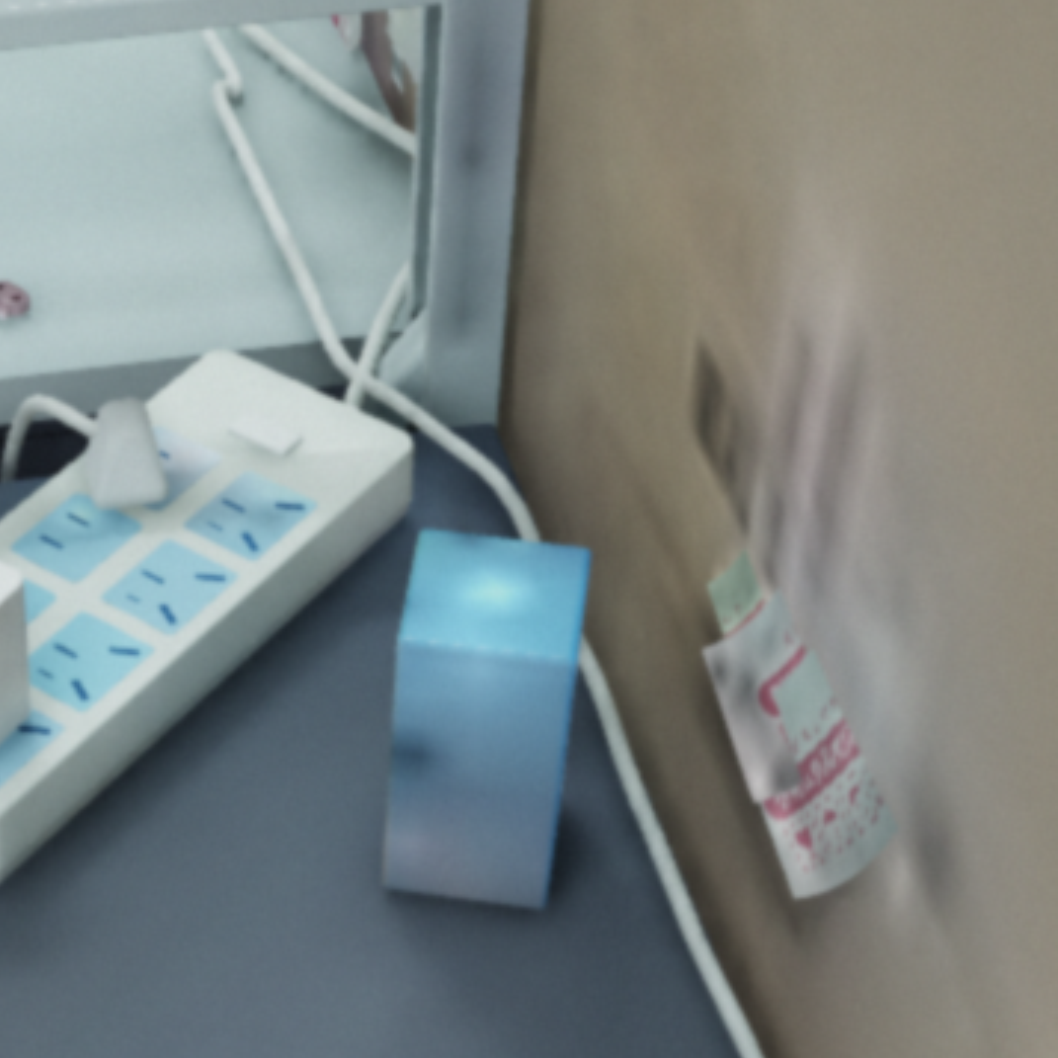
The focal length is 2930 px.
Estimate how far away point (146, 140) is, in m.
1.206
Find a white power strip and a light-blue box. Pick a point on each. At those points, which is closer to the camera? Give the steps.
White power strip: at (170, 576), depth ≈ 96.6 cm
Light-blue box: at (475, 623), depth ≈ 84.0 cm
Compare the depths: 84.0 < 96.6
Closer to the camera: light-blue box
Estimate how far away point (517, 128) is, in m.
0.989
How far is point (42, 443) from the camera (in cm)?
230.7
